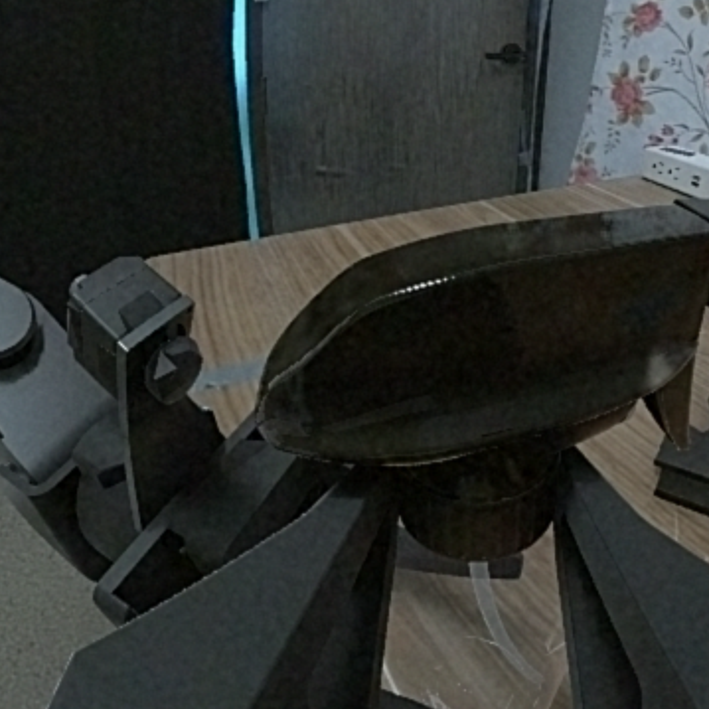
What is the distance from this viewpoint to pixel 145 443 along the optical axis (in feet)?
0.491

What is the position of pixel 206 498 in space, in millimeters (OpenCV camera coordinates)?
(-48, 46, 164)

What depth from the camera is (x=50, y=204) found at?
144.0 centimetres

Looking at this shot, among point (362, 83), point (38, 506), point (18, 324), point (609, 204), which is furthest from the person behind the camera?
point (362, 83)

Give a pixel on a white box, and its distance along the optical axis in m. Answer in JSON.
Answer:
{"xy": [704, 170], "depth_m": 0.537}

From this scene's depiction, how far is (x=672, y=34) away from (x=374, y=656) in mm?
837

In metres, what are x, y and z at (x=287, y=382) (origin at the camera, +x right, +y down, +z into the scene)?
(-0.010, 0.004, 0.077)

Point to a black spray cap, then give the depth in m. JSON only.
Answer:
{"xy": [508, 315], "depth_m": 0.072}

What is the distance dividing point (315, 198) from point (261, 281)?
55.06 inches

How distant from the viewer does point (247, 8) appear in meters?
1.345

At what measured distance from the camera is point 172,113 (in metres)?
1.426

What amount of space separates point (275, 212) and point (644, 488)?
5.457ft

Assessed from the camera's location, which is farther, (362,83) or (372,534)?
(362,83)

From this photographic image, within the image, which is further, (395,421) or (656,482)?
(656,482)

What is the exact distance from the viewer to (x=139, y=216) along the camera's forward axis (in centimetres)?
155.7

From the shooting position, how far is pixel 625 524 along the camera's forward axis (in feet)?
0.217

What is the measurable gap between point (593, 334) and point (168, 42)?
5.263 ft

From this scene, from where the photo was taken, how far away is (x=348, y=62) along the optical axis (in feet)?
5.088

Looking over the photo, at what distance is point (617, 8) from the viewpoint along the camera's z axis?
619mm
